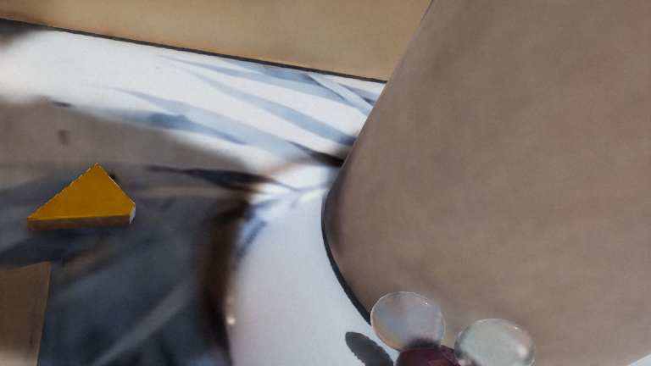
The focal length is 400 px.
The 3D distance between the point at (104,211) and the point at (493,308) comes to 8.7 centimetres.
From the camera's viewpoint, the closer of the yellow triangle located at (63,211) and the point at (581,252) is the point at (581,252).
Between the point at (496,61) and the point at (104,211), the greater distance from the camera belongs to the point at (104,211).
